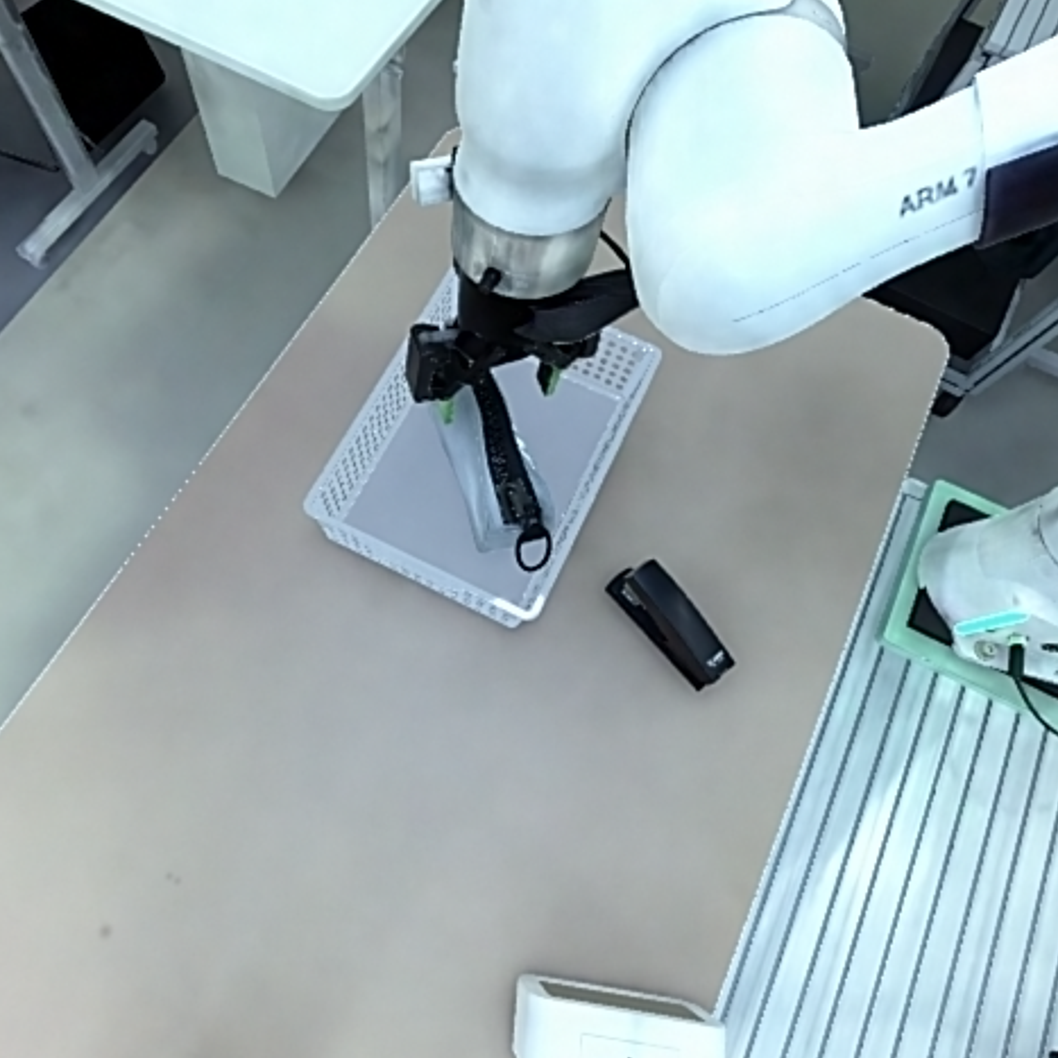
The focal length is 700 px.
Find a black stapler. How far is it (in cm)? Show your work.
Position in the image: (680, 644)
Edge pixels: (625, 570), (721, 675)
Size in pixels = sqrt((721 - 625)^2 + (675 - 570)^2) = 142 px
Physical size: about 11.7 cm
Depth = focal length * physical size / size in pixels = 700 * 11.7 / 142 = 57.7 cm
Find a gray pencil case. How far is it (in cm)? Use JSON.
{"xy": [483, 472], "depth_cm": 57.4}
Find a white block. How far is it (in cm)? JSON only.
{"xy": [569, 1036], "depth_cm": 46.2}
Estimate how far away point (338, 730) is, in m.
0.590
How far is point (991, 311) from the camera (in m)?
1.586
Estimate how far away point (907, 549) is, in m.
0.809
